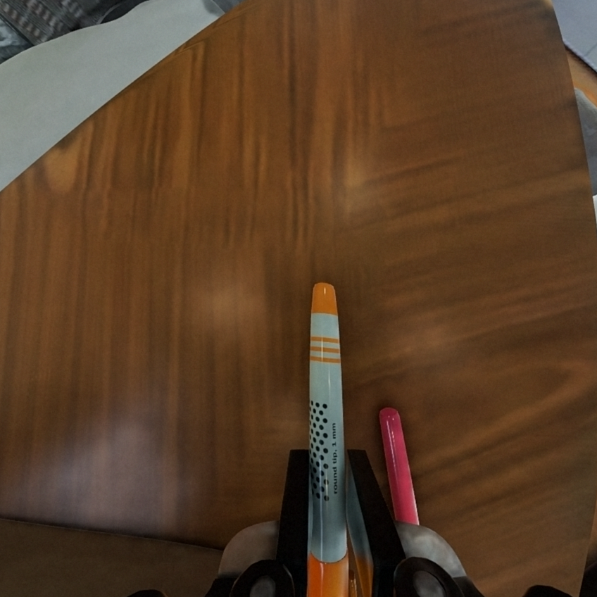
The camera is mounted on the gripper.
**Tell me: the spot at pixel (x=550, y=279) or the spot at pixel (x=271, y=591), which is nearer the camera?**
spot at pixel (x=271, y=591)

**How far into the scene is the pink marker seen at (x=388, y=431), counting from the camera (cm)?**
10.4

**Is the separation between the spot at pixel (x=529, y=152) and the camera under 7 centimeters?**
No

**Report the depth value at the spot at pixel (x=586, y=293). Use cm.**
10.7

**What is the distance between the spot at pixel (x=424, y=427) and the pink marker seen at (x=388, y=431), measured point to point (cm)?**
2.2

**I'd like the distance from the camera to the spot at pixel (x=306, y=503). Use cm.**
6.5

